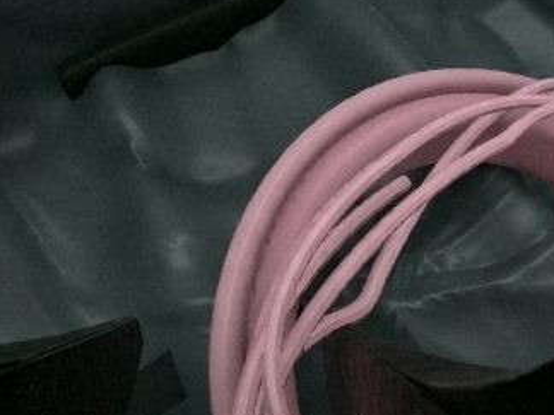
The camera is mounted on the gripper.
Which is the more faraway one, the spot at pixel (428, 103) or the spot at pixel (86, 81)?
the spot at pixel (86, 81)
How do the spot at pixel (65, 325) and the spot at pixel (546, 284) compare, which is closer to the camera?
the spot at pixel (546, 284)
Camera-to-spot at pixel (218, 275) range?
163 mm
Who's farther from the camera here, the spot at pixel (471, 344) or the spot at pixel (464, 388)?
the spot at pixel (471, 344)
